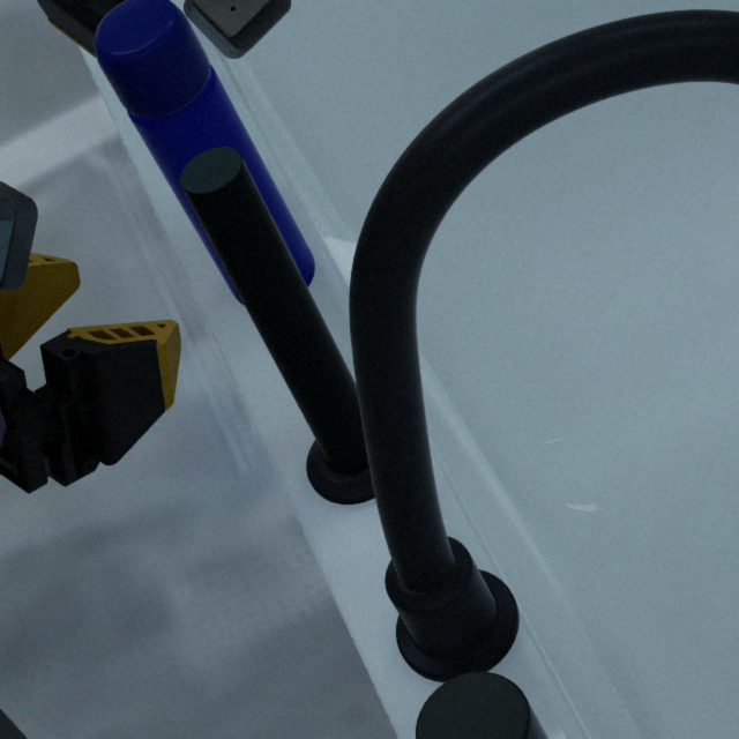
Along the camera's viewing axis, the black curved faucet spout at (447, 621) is 95.4 centimetres out.
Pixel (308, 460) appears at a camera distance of 106.6 centimetres.
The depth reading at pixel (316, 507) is 105.7 centimetres.
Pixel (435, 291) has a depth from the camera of 155.8 centimetres.
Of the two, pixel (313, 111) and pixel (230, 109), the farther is pixel (313, 111).
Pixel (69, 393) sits 100.6 centimetres from the camera.
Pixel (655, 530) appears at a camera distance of 157.1 centimetres.
